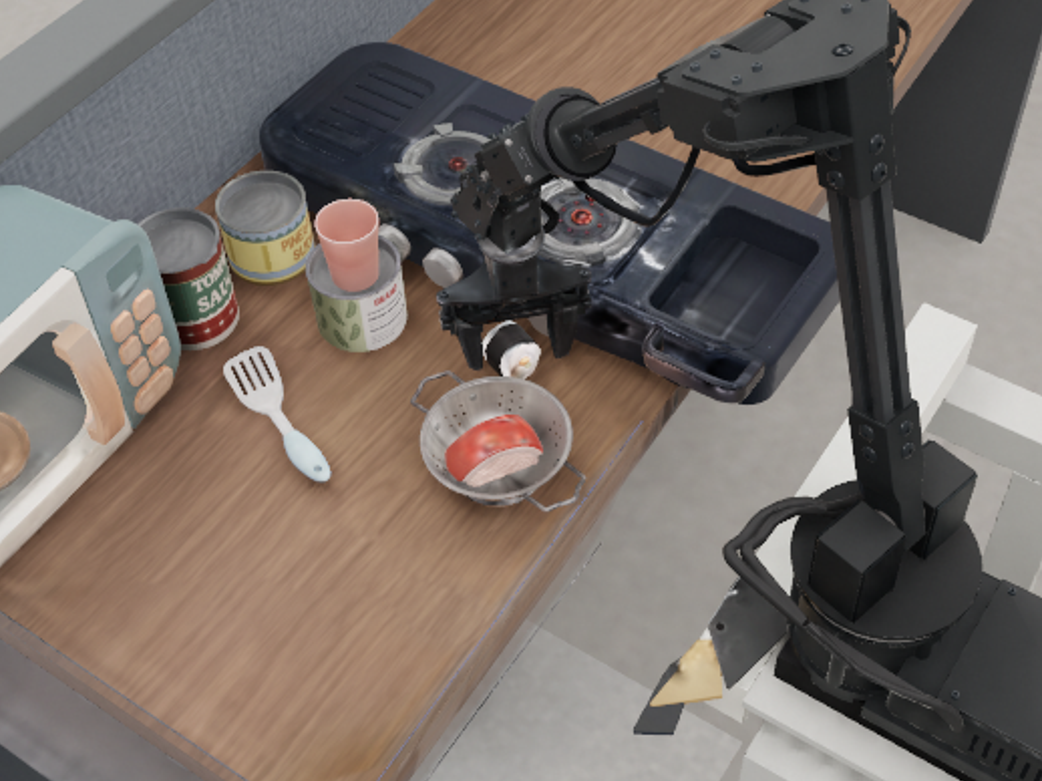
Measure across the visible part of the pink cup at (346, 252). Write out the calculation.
Physical span ≈ 6.2 cm
Edges: (346, 199), (346, 291)
Span in the image = 291 - 199 = 92 px
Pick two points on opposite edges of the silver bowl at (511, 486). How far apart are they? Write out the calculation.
Physical span ≈ 9.6 cm
Edges: (420, 435), (571, 446)
Span in the image = sqrt((571 - 420)^2 + (446 - 435)^2) = 151 px
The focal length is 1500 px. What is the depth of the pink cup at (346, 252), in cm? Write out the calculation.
Depth = focal length * physical span / span in the image = 1500 * 6.2 / 92 = 101.1 cm
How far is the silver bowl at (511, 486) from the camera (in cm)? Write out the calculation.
Depth = focal length * physical span / span in the image = 1500 * 9.6 / 151 = 95.4 cm
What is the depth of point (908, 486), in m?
0.74
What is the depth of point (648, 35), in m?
1.27
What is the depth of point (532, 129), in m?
0.80
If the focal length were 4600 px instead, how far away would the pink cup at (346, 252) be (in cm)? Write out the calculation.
Depth = focal length * physical span / span in the image = 4600 * 6.2 / 92 = 310.0 cm
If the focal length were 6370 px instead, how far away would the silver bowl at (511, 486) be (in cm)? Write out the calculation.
Depth = focal length * physical span / span in the image = 6370 * 9.6 / 151 = 405.0 cm
